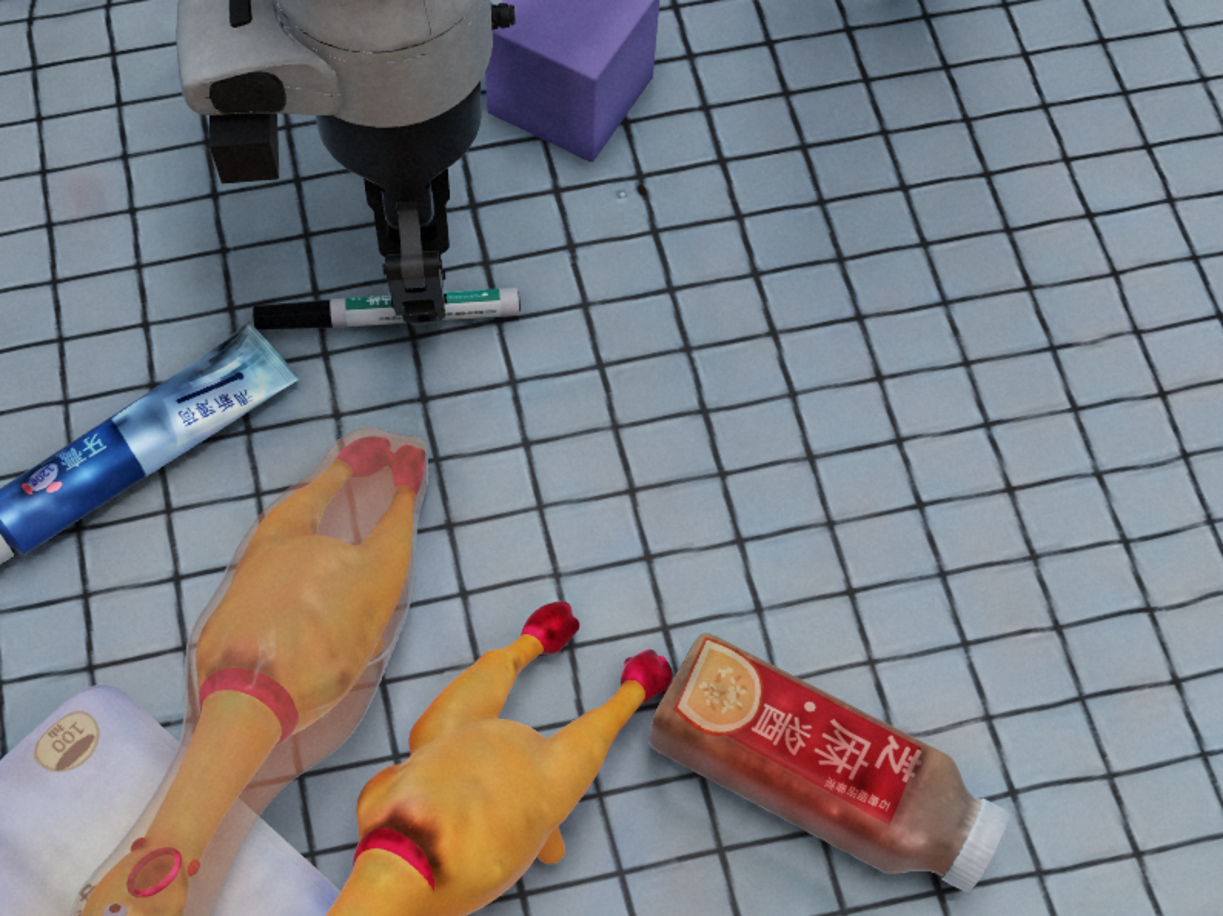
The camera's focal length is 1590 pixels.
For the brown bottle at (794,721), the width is 6 cm.
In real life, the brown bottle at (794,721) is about 15 cm long.
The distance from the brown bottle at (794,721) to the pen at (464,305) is 29 cm.
